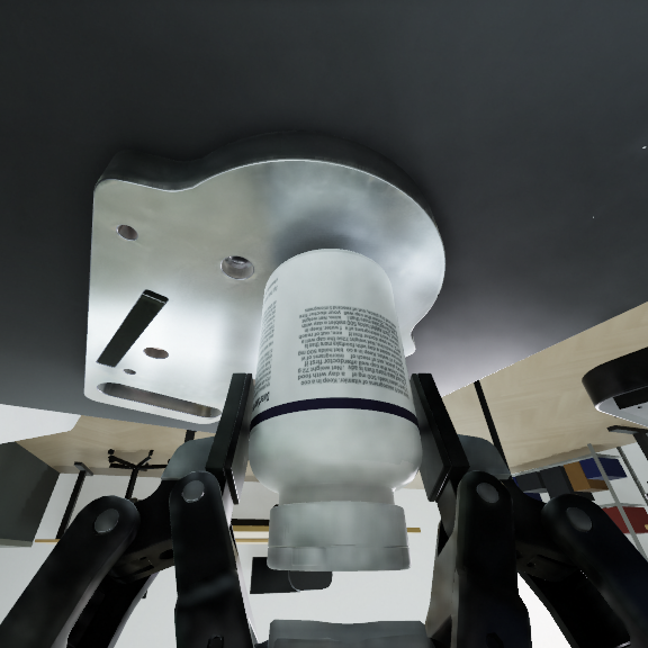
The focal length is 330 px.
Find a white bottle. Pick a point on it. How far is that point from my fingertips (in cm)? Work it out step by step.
Where the fingertips would meet: pixel (330, 383), depth ≈ 12.7 cm
White bottle: pixel (330, 397), depth ≈ 8.9 cm
Forward = object depth − fingertip depth = 8.9 − 12.7 = -3.8 cm
Right of the fingertips ≈ -0.2 cm
Down from the fingertips ≈ -0.3 cm
Straight-line distance = √(forward² + right² + down²) = √((-3.8)² + (-0.2)² + (-0.3)²) = 3.8 cm
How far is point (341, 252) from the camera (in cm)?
12.3
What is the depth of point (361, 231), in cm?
13.4
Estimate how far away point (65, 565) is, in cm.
6.7
